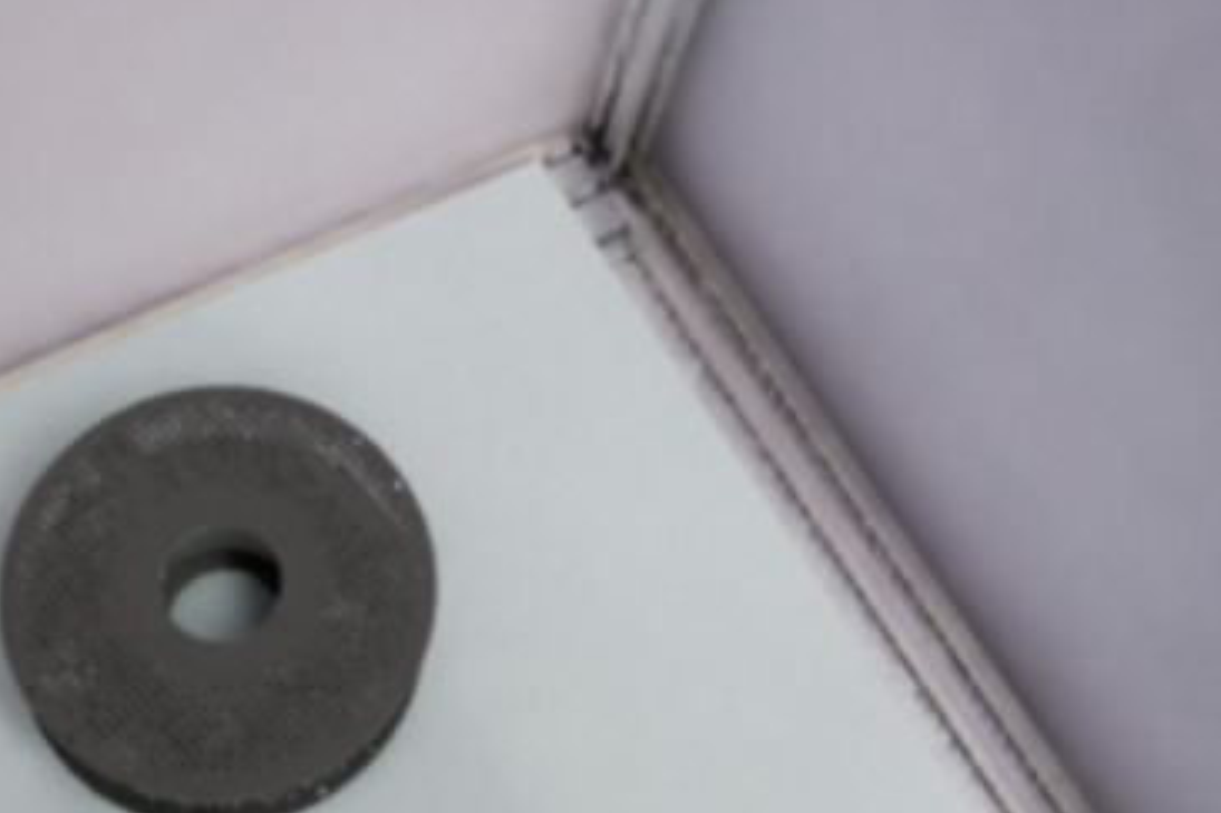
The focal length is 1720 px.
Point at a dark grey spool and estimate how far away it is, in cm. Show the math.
Location: (235, 526)
Opposite edges: (10, 537), (421, 674)
Span in pixels = sqrt((421 - 10)^2 + (674 - 537)^2) = 433 px
Real span: about 20.0 cm
Distance = focal length * real span / span in pixels = 1720 * 20.0 / 433 = 79.4 cm
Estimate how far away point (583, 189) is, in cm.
101.5
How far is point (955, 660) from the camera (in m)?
0.944
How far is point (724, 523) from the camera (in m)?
0.914
